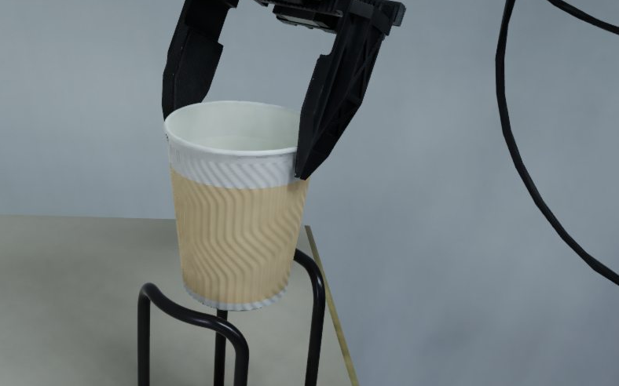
What depth does the camera see the surface at [139, 226] at? -> 70.9 centimeters
Check which of the surface at [191, 169] and the surface at [119, 350] is farther from the camera. -> the surface at [119, 350]
How far is the surface at [308, 169] from me, looking through this camera? -> 34.3 centimeters
Work out how far the surface at [298, 247] is from the camera's viewpoint. -> 70.0 centimeters
Please report the distance between the lens and the surface at [187, 180]. -> 34.8 centimeters
What depth would a depth sensor at the camera report for the surface at [349, 97]? -> 33.5 centimeters
